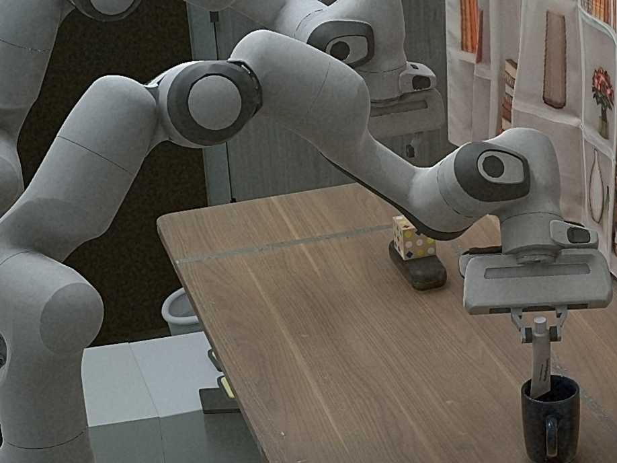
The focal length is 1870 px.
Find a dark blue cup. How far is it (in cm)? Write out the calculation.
Location: (543, 442)
Opposite edges: (522, 420), (580, 420)
Size in the image = 580 - 522 = 58 px
True size ~ 7.9 cm
Distance from the camera = focal length * true size / size in the image = 1870 * 7.9 / 58 = 254.7 cm
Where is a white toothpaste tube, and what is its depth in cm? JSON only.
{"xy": [540, 389], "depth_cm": 255.6}
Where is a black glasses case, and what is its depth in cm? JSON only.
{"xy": [436, 272], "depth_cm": 307.2}
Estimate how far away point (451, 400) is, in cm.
275.5
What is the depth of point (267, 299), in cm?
308.5
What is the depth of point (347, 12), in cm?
288.2
